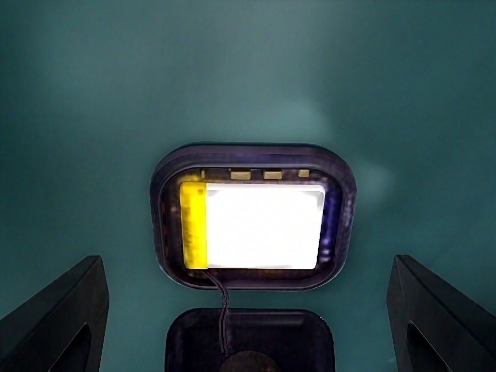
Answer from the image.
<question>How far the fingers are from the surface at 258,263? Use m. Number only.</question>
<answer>0.015</answer>
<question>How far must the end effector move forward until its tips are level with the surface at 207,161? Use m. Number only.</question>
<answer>0.013</answer>
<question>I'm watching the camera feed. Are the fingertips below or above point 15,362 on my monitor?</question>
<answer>above</answer>
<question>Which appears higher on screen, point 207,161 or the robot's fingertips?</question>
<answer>point 207,161</answer>
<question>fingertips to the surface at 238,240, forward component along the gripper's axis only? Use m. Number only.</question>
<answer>0.013</answer>
